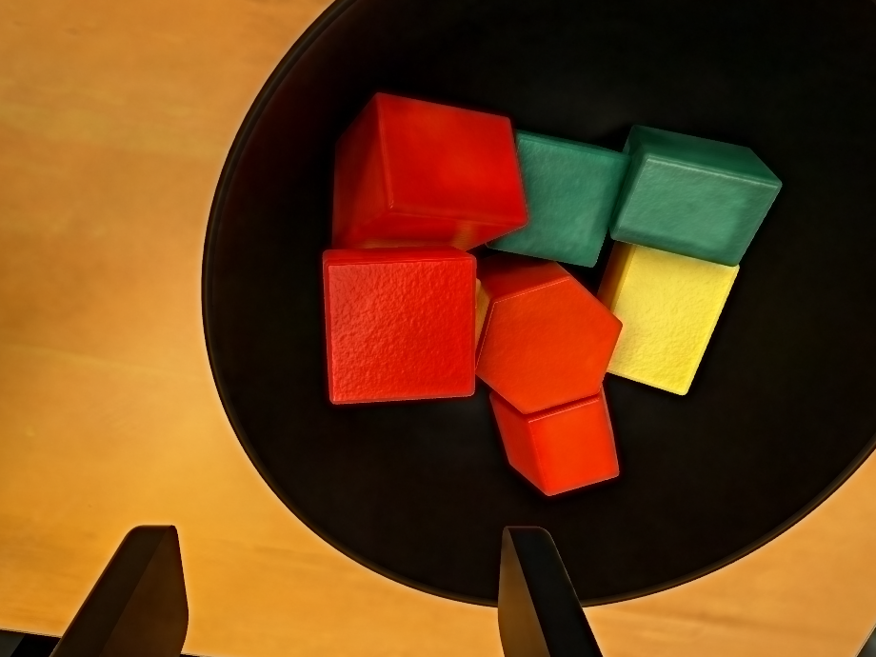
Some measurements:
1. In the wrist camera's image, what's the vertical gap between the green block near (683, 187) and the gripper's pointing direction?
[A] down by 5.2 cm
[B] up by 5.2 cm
B
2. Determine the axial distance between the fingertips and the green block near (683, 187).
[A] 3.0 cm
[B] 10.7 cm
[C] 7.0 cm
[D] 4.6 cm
C
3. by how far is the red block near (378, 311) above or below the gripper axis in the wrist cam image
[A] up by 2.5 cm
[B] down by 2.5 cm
A
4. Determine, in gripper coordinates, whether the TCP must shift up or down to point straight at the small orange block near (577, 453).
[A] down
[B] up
A
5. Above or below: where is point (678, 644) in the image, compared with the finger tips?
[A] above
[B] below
B
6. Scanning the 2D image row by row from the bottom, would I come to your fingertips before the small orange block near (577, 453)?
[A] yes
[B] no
A
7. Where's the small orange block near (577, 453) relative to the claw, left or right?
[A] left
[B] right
B
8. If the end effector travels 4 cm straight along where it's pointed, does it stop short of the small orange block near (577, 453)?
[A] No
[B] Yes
B
